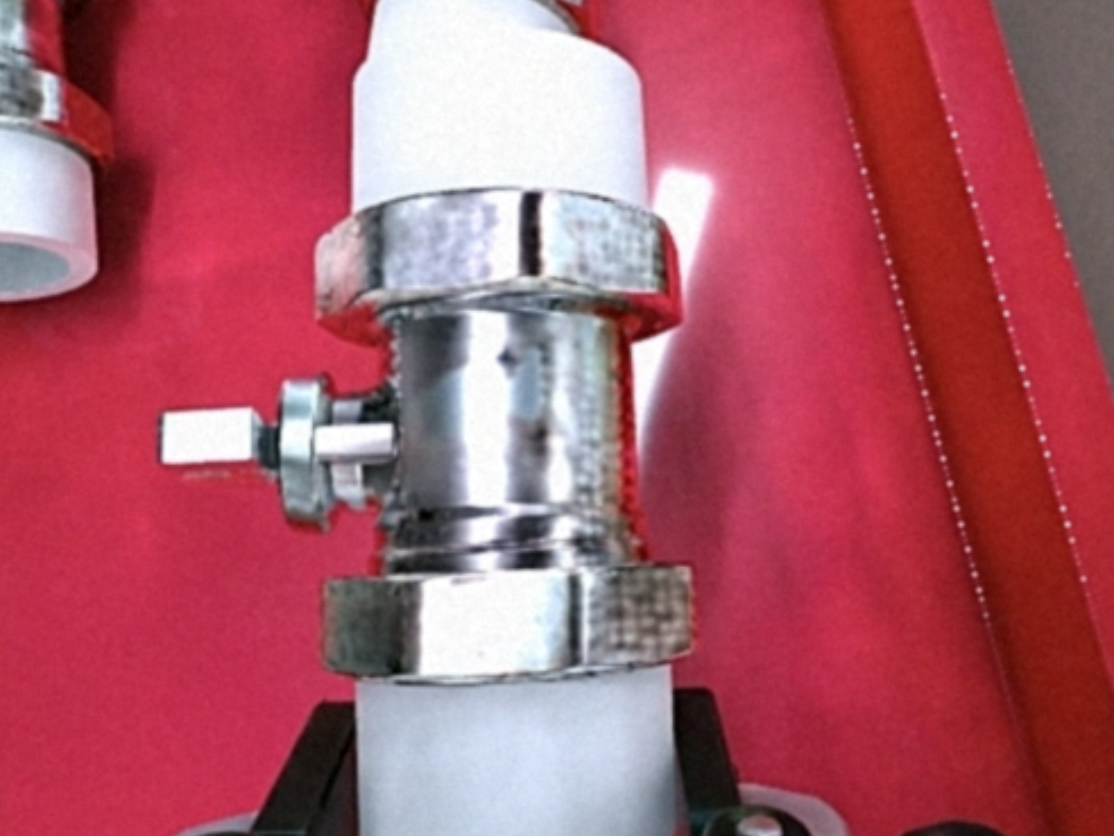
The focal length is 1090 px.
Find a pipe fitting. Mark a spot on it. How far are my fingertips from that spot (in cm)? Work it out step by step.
Where the fingertips would meet: at (530, 759), depth ≈ 16.1 cm
Pipe fitting: at (492, 268), depth ≈ 12.7 cm
Ahead = object depth - fingertip depth = 12.7 - 16.1 = -3.4 cm
Right of the fingertips ≈ -0.1 cm
Down from the fingertips ≈ -6.8 cm
Straight-line distance = √(ahead² + right² + down²) = √((-3.4)² + (-0.1)² + (-6.8)²) = 7.6 cm
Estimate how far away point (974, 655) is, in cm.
21.4
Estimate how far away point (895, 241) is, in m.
0.229
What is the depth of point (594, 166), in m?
0.138
